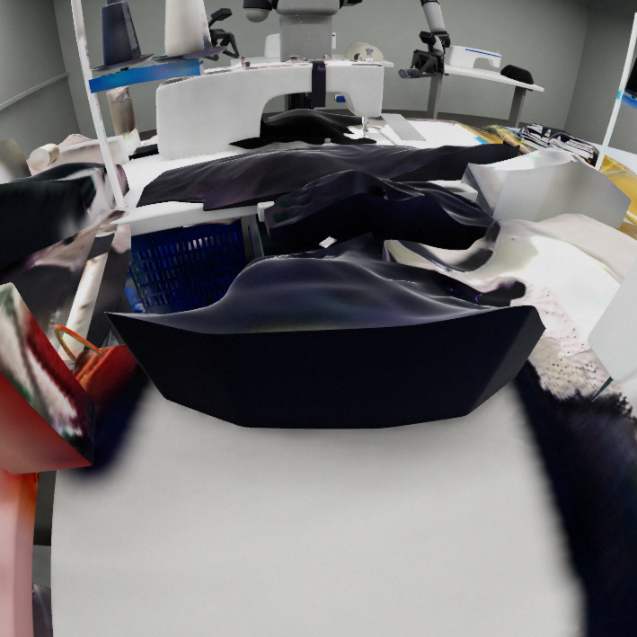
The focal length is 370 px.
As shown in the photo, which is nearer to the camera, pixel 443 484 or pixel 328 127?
pixel 443 484

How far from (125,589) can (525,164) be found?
859 mm

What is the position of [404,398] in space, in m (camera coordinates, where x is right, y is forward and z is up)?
(0.074, 0.307, -0.068)

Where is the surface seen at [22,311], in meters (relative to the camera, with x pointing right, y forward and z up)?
(-0.233, 0.229, 0.007)

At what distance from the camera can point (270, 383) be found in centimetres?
28.9

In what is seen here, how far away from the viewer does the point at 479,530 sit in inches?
10.57

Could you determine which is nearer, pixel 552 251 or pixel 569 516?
pixel 569 516

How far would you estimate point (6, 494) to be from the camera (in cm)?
25.8

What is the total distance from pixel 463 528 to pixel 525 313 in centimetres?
18.9

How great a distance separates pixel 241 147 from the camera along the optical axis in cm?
80.1

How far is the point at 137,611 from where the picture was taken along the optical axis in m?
0.210

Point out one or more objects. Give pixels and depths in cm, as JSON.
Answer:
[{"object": "dark fabric", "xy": [311, 211], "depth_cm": 56.3}, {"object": "white curved block", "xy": [545, 191], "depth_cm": 60.1}, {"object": "white sewing machine", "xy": [208, 109], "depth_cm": 73.7}]

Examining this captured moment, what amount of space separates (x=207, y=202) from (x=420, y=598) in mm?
659

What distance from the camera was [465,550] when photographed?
257 mm

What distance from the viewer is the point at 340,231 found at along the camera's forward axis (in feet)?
2.024

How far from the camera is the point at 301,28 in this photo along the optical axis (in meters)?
0.955

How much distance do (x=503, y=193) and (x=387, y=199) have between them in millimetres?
265

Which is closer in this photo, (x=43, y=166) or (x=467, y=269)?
(x=467, y=269)
